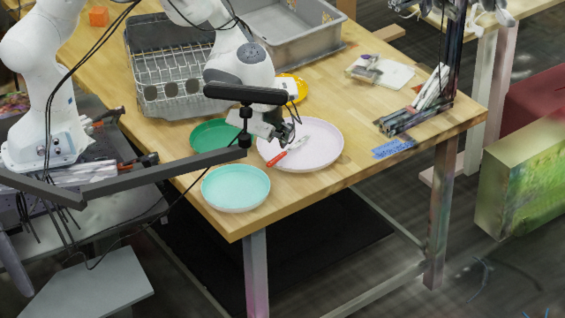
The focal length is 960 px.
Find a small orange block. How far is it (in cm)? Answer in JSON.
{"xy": [99, 19], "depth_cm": 322.1}
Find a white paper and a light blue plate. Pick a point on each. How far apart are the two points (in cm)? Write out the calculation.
White paper: at (397, 73), depth ~ 297.0 cm
Light blue plate: at (217, 187), depth ~ 256.3 cm
Offset across the image ~ 62.9 cm
Depth offset = 297.0 - 256.3 = 40.7 cm
Total distance = sqrt(offset across the image**2 + depth offset**2) = sqrt(62.9**2 + 40.7**2) = 74.9 cm
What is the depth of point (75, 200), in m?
1.892
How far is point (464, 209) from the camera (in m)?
3.557
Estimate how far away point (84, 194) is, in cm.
187.5
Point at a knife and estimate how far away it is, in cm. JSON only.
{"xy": [305, 139], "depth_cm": 271.3}
